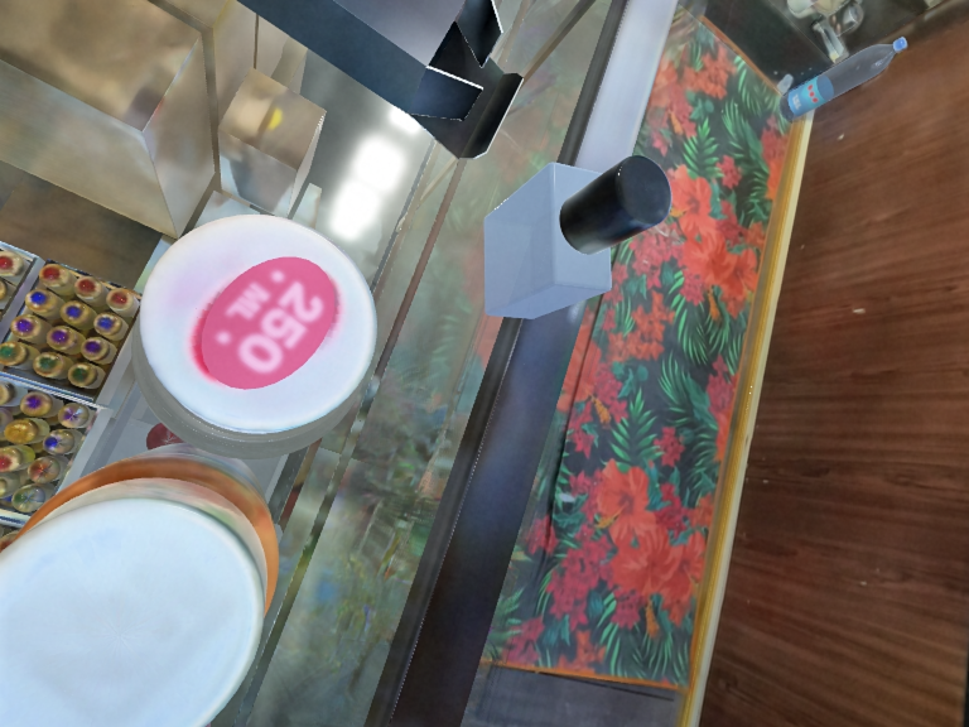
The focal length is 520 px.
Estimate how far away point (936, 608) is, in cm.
107.2
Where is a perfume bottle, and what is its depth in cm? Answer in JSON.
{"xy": [565, 275], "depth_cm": 19.5}
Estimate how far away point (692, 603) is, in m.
1.510
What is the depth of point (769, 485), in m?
1.500
